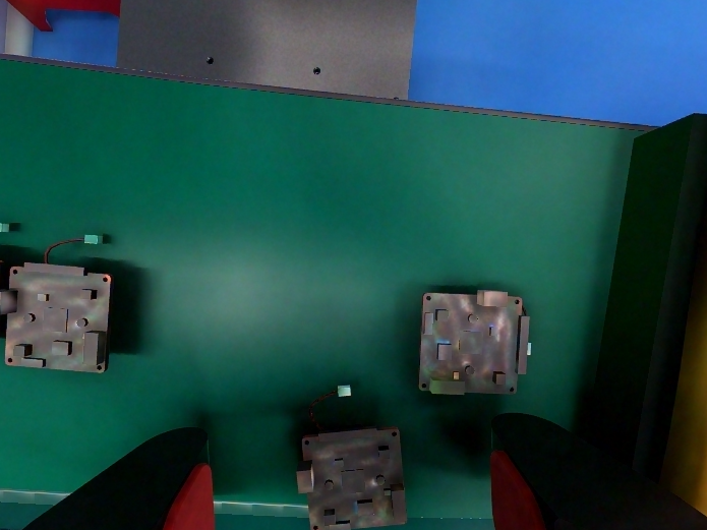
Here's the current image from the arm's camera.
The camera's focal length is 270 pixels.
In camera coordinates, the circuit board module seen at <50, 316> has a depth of 0.099 m.
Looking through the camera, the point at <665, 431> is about 0.106 m away.
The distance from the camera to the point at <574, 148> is 0.123 m.
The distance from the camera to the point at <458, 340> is 0.106 m.
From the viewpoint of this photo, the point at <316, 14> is 0.479 m away.
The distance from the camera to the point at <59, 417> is 0.115 m.
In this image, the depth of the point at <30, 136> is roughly 0.113 m.
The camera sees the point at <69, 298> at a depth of 0.099 m.
